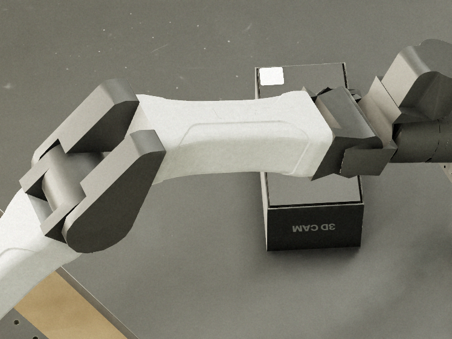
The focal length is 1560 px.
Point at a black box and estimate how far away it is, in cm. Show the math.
Location: (318, 235)
Endpoints: (263, 211), (364, 206)
Size in the image = sqrt((364 - 263)^2 + (211 - 206)^2) = 101 px
Physical size: about 10.4 cm
Distance = focal length * physical size / size in the image = 1560 * 10.4 / 101 = 160.6 cm
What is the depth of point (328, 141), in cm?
138.0
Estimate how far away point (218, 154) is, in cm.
134.8
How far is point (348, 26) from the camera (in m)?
1.862
